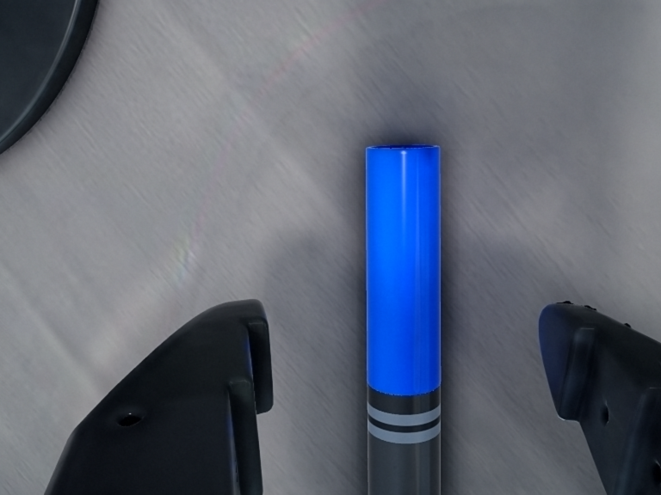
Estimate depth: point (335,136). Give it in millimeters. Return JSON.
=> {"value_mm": 135}
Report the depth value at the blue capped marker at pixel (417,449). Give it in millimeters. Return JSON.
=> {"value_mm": 129}
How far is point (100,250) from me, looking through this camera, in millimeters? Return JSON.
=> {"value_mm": 153}
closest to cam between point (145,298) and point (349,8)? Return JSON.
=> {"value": "point (349,8)"}
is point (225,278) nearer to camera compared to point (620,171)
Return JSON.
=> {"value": false}
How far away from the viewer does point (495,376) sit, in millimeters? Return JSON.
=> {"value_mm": 137}
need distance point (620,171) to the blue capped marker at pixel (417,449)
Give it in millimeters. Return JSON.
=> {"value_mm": 63}
